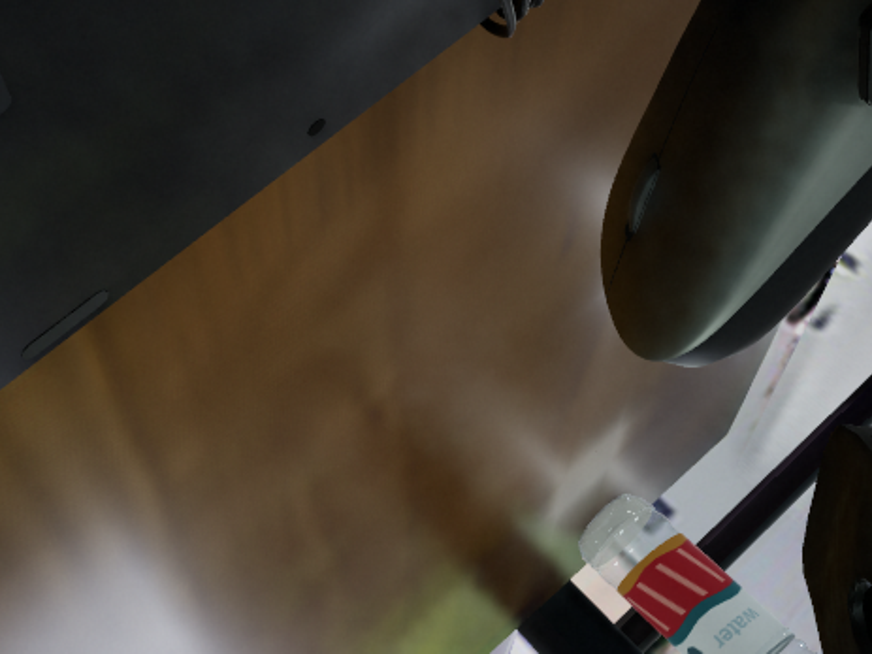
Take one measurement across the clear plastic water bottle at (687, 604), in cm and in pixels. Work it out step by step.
True size ≈ 6.2 cm
Edges: (661, 634), (721, 568)
Apparent size = √((721 − 661)² + (634 − 568)²) = 89 px
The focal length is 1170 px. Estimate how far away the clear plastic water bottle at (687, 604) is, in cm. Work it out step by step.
Depth = focal length × true size / apparent size = 1170 × 6.2 / 89 = 81.5 cm
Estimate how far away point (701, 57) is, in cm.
19.5
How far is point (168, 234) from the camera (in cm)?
25.0
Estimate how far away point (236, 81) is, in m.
0.224
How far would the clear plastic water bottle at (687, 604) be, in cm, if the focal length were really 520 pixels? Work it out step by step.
Depth = focal length × true size / apparent size = 520 × 6.2 / 89 = 36.2 cm
